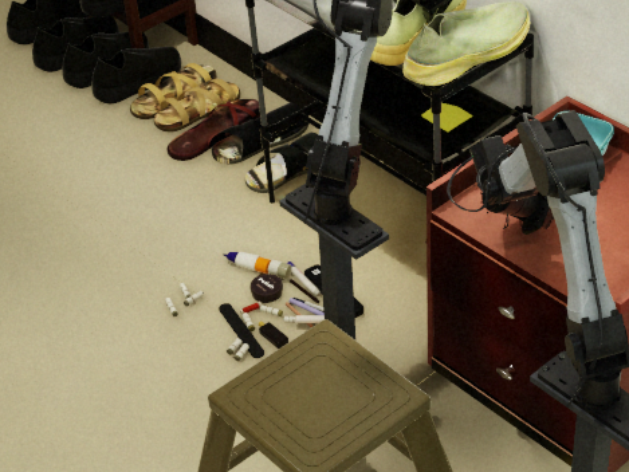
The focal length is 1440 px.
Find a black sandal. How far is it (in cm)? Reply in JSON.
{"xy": [250, 140], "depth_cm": 343.0}
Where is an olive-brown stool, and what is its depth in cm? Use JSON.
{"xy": [344, 394], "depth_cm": 232.8}
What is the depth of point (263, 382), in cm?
235.6
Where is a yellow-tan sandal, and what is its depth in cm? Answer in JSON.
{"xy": [193, 74], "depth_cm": 370.1}
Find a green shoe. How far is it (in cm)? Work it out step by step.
Location: (470, 31)
Endpoints: (451, 12), (476, 64)
Size in pixels = √((476 - 451)² + (64 - 12)²) = 58 px
Actual size ≈ 11.2 cm
Depth = focal length · actual size / size in pixels = 1440 · 11.2 / 58 = 278.1 cm
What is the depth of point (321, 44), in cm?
312.3
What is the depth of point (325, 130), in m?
2.51
